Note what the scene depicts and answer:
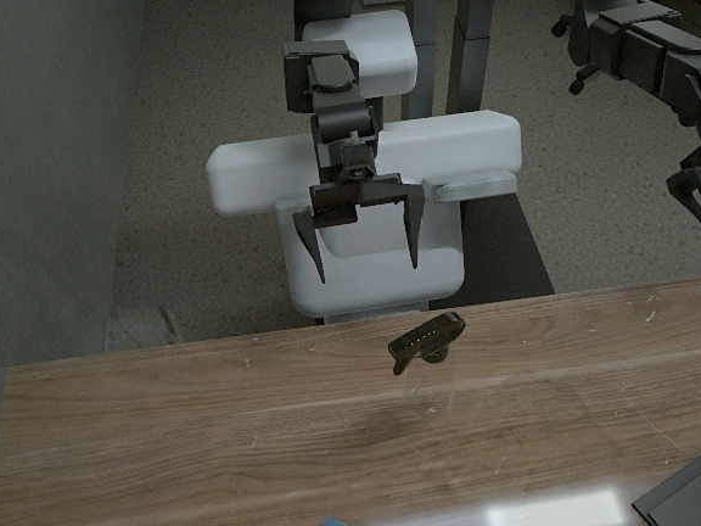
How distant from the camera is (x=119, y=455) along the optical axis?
2.543 feet

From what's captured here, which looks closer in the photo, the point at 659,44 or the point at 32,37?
the point at 659,44

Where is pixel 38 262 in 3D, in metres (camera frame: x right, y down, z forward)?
(-0.721, -0.001, 1.524)

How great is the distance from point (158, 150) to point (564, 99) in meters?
1.503

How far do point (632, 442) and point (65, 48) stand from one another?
1795 millimetres

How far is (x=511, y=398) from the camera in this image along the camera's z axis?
79.6 cm

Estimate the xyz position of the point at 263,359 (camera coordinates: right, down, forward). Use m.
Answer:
(-0.112, 0.125, 0.843)

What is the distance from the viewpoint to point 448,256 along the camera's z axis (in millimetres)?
1142

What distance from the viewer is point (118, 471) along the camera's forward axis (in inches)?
30.07

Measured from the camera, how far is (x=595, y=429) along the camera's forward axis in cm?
76.9

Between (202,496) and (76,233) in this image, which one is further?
(76,233)

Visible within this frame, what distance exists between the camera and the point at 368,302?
1156 mm

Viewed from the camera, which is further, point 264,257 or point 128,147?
point 128,147

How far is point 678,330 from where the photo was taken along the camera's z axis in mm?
842

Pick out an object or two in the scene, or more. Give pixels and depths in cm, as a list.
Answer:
- black spray cap (438, 333): 65.5 cm
- clear bottle (422, 399): 73.5 cm
- black holder (697, 496): 70.6 cm

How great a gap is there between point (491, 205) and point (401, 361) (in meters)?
1.220

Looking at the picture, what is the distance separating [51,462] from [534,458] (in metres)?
0.565

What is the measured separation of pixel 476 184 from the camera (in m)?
1.016
